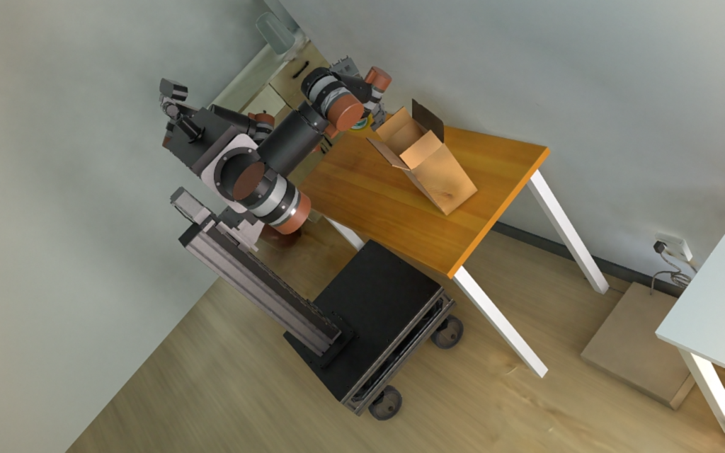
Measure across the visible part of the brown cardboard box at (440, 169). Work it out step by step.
Physical size: about 35.1 cm
Endpoints: (391, 116), (467, 198)
Size in the image = sqrt((467 - 391)^2 + (198 - 116)^2) = 112 px
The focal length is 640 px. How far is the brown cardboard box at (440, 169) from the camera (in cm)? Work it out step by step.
Depth = focal length * physical size / size in the image = 640 * 35.1 / 112 = 200.6 cm
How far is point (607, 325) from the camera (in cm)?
220.7
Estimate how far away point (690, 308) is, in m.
1.348
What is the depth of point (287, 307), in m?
2.323
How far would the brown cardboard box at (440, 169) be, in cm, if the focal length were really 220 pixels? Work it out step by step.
Depth = focal length * physical size / size in the image = 220 * 35.1 / 112 = 68.9 cm
